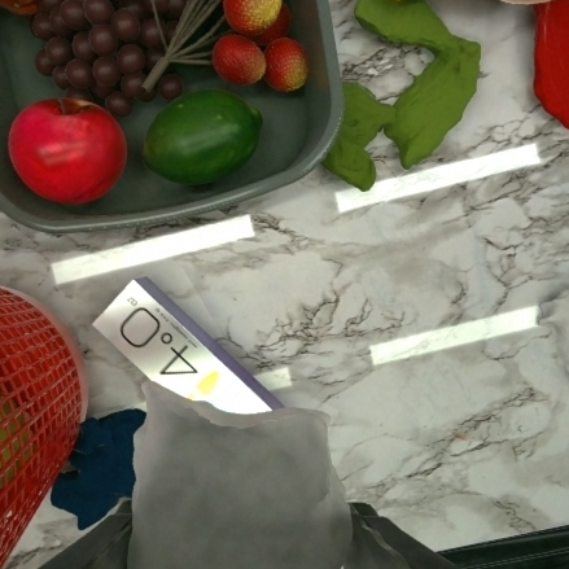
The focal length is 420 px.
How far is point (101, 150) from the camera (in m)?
0.277
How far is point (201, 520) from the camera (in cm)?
7.7
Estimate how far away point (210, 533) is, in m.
0.076
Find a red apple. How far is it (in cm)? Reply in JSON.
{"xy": [91, 163], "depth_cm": 27.4}
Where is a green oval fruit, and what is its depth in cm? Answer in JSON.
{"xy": [219, 143], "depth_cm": 27.7}
